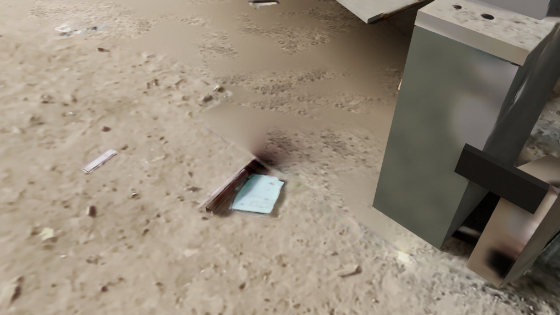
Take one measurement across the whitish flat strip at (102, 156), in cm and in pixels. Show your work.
Physical span: about 5.1 cm
Edge pixels: (85, 170), (113, 149)
Span in pixels = sqrt((113 - 85)^2 + (170 - 149)^2) = 35 px
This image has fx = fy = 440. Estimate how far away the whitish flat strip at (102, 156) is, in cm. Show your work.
Depth = focal length * physical span / span in pixels = 440 * 5.1 / 35 = 64.1 cm
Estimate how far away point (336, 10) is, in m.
1.017
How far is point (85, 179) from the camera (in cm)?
61.3
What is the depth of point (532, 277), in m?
0.508
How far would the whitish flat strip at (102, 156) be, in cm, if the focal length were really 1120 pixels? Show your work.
Depth = focal length * physical span / span in pixels = 1120 * 5.1 / 35 = 163.2 cm
